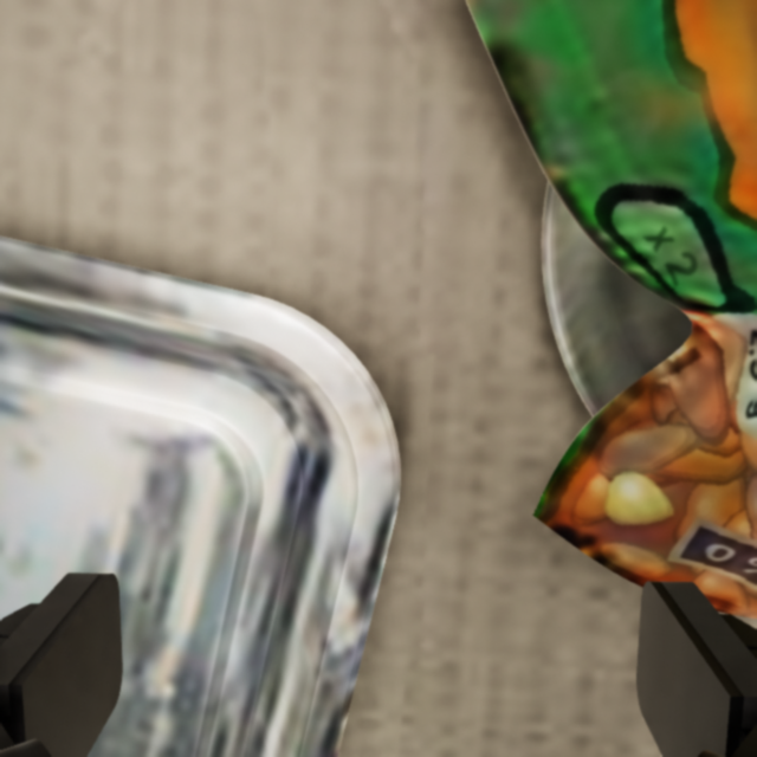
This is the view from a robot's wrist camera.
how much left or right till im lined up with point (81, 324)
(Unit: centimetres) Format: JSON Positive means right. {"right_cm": -7.1}
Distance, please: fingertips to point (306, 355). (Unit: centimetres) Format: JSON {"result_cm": 7.2}
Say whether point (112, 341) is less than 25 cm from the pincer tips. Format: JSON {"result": true}
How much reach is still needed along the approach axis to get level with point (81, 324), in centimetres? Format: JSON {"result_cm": 7.1}
